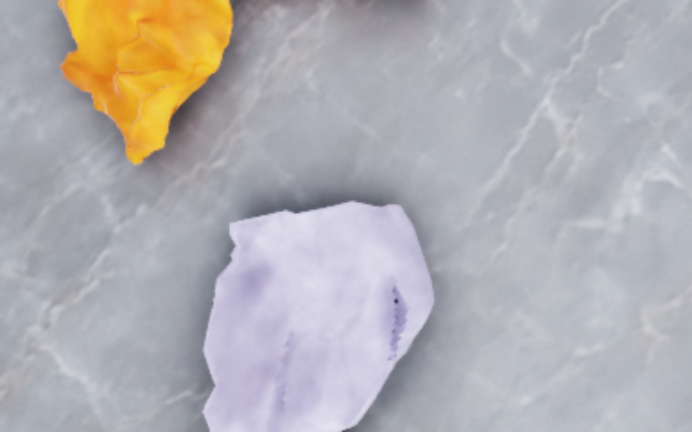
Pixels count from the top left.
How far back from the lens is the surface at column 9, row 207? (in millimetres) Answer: Around 159 millimetres.
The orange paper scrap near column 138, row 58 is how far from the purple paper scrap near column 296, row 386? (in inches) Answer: Around 3.4 inches.
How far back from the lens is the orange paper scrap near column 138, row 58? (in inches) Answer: Around 6.0 inches.
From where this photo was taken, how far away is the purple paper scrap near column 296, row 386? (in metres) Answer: Around 0.142 metres.
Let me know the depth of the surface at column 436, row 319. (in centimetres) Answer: Around 16.0 centimetres.
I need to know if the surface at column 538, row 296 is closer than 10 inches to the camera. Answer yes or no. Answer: Yes.
